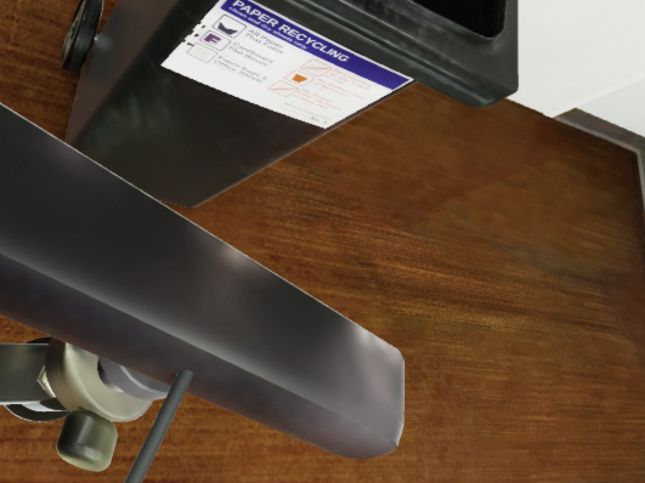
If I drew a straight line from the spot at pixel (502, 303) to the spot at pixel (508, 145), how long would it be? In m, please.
0.62
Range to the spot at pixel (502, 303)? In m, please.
2.28
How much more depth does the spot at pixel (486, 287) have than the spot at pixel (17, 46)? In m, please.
0.72
